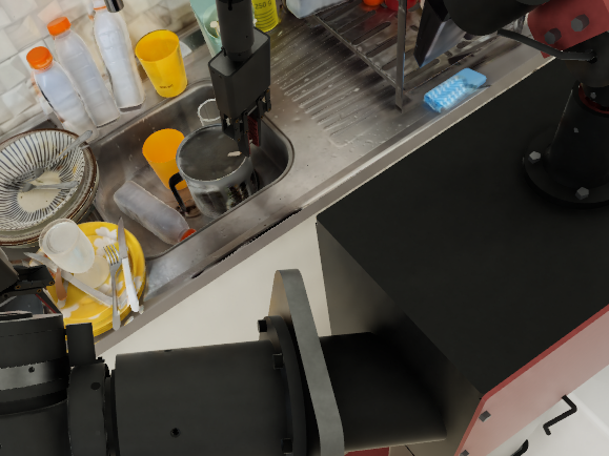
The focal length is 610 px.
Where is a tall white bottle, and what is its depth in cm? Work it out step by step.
Location: (80, 58)
Edges: (62, 31), (107, 122)
Apparent size = √((107 − 62)² + (122 − 31)²) = 102 px
Real size ≈ 19.0 cm
Distance from the camera = focal length × real size ÷ apparent size = 610 × 19.0 ÷ 102 = 113.6 cm
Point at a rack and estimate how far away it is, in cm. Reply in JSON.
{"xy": [425, 45], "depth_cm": 98.8}
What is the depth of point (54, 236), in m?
0.98
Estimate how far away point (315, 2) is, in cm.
121.5
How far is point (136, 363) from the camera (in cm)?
43.0
